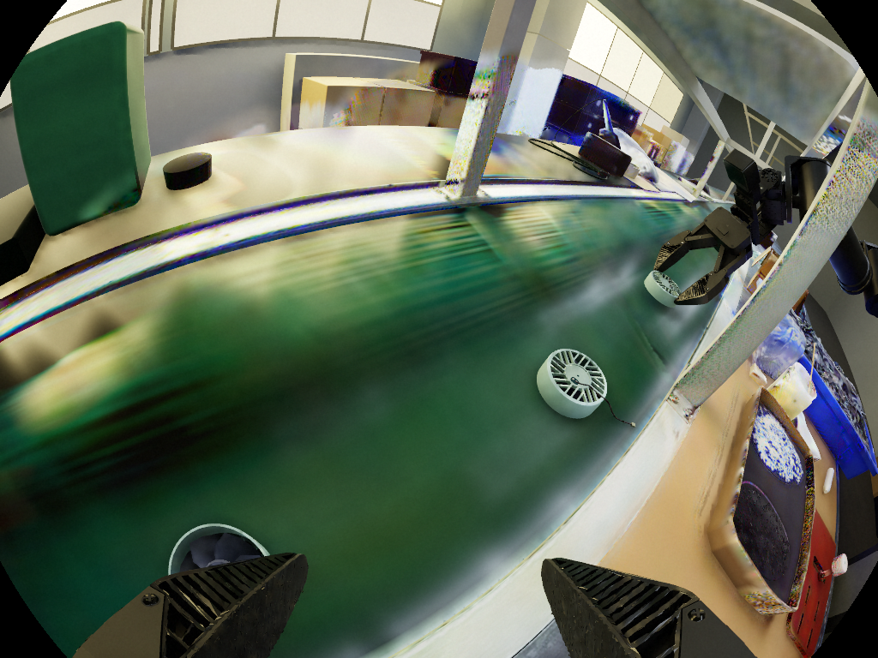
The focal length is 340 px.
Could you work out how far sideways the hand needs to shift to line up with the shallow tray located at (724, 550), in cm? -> right 24.7 cm
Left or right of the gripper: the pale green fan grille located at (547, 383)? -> right
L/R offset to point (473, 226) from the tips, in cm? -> right 5.5 cm
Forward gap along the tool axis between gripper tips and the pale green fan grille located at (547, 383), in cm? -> 16.9 cm
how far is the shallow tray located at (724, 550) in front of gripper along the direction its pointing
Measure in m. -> 0.072 m
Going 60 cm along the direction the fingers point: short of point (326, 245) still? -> no
